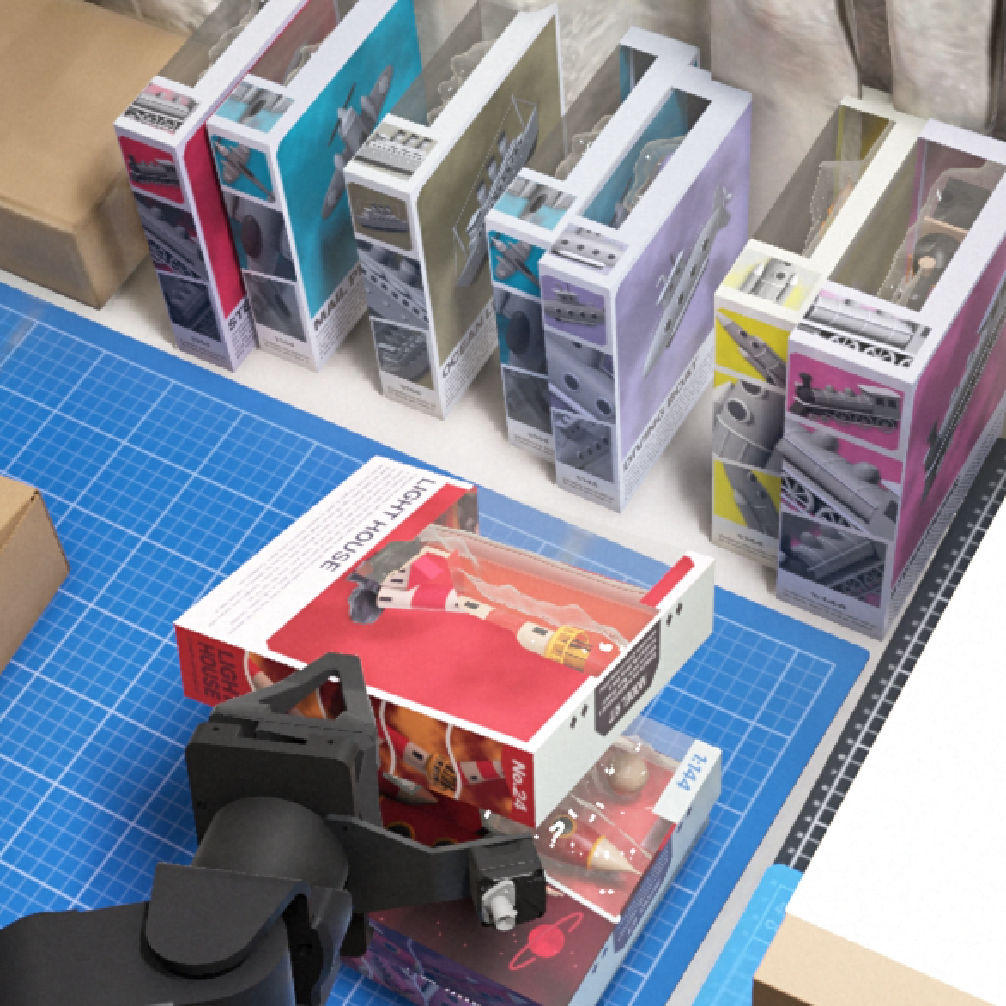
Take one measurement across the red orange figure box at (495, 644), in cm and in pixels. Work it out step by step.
True span ≈ 18.6 cm
Edges: (255, 555), (648, 702)
Span in the image = √((648 - 255)² + (702 - 555)²) = 420 px
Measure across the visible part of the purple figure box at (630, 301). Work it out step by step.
True span ≈ 23.3 cm
Edges: (580, 496), (692, 65)
Span in the image = √((692 - 580)² + (496 - 65)²) = 445 px
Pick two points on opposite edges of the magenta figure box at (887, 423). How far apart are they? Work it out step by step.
True span ≈ 25.8 cm
Edges: (852, 629), (941, 122)
Span in the image = √((941 - 852)² + (629 - 122)²) = 515 px
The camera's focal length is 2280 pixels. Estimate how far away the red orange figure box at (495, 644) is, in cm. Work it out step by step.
Depth = focal length × true span / span in the image = 2280 × 18.6 / 420 = 101.0 cm
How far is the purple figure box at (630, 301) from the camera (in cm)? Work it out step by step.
Depth = focal length × true span / span in the image = 2280 × 23.3 / 445 = 119.4 cm
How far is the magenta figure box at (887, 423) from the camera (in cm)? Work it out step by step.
Depth = focal length × true span / span in the image = 2280 × 25.8 / 515 = 114.2 cm
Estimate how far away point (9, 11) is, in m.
1.399
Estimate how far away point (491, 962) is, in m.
1.015
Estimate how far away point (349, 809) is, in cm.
85.8
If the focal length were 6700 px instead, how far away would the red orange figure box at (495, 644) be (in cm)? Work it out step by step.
Depth = focal length × true span / span in the image = 6700 × 18.6 / 420 = 296.7 cm
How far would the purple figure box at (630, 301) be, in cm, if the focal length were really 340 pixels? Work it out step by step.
Depth = focal length × true span / span in the image = 340 × 23.3 / 445 = 17.8 cm
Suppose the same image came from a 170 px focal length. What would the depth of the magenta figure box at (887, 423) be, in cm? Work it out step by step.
Depth = focal length × true span / span in the image = 170 × 25.8 / 515 = 8.5 cm
